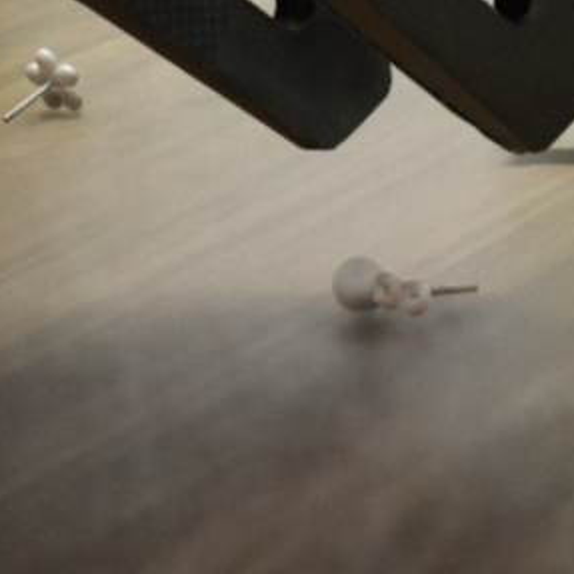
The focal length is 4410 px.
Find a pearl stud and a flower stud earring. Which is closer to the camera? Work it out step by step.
Pearl stud: at (357, 275), depth ≈ 51.4 cm
Flower stud earring: at (55, 97), depth ≈ 67.6 cm
Comparison: 51.4 < 67.6
Answer: pearl stud
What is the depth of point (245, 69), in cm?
50.8
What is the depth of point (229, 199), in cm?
59.7
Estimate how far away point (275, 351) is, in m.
0.506
